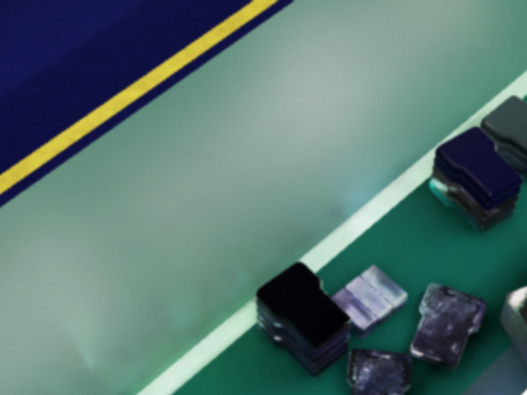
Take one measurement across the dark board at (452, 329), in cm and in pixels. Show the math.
True span ≈ 8.5 cm
Endpoints: (422, 318), (469, 335)
Span in the image = sqrt((469 - 422)^2 + (335 - 318)^2) = 50 px
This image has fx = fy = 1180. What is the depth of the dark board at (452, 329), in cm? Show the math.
Distance from the camera = focal length * true span / span in the image = 1180 * 8.5 / 50 = 200.6 cm
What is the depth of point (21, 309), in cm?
205.2
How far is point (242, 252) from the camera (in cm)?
212.3
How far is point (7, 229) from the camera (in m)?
2.148
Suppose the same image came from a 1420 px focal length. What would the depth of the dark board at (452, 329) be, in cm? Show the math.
Distance from the camera = focal length * true span / span in the image = 1420 * 8.5 / 50 = 241.4 cm
